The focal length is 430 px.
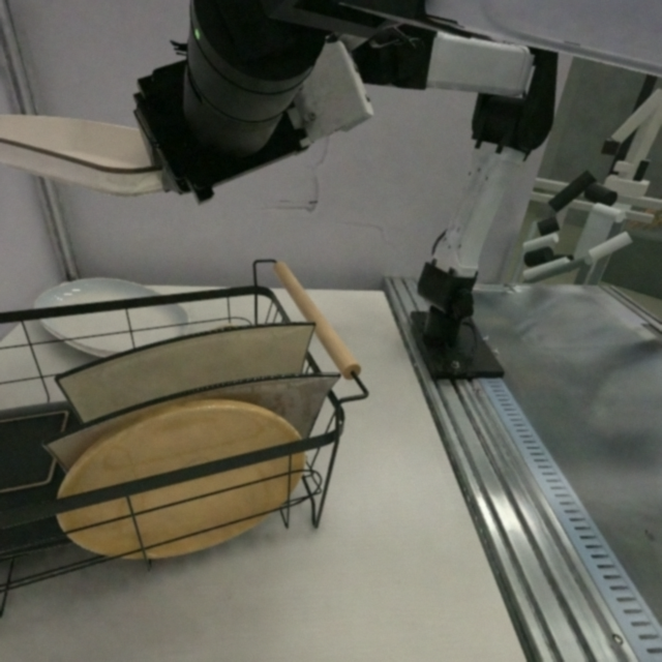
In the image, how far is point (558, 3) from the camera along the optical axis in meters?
0.123

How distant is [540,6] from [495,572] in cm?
51.0

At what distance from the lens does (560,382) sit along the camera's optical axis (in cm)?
73.2

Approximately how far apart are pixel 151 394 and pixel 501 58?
55.6cm

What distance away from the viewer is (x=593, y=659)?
1.270 feet

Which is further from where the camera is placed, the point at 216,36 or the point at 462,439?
the point at 462,439

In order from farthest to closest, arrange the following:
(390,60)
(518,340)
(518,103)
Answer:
(518,340)
(518,103)
(390,60)

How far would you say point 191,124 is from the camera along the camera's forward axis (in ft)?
0.854

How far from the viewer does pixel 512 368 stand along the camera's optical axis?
0.757 meters

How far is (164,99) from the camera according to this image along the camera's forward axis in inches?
10.35

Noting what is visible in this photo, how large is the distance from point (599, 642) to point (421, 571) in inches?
6.53

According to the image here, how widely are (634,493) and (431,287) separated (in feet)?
1.273

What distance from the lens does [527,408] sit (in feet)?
2.194

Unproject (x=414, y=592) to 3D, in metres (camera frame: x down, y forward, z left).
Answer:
(0.259, 0.426, -0.083)

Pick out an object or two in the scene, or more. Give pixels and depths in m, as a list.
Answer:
- black wire dish rack [338, 358]: 0.410 m

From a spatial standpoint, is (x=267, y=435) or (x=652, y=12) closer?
(x=652, y=12)

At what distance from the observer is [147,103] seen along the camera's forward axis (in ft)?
0.868

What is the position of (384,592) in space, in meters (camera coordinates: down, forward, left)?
(0.258, 0.424, -0.053)
